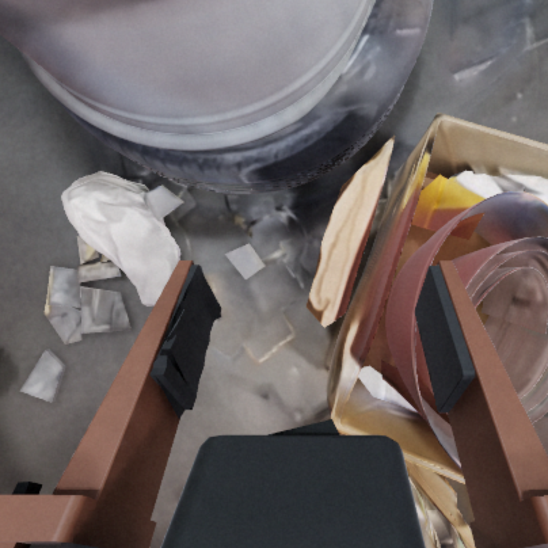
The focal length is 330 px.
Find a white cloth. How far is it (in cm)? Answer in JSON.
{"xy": [98, 197], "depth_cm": 42.6}
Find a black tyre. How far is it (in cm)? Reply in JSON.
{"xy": [274, 164], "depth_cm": 42.4}
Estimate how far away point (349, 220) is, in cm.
34.7
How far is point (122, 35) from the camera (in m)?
0.25
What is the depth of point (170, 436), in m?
0.09
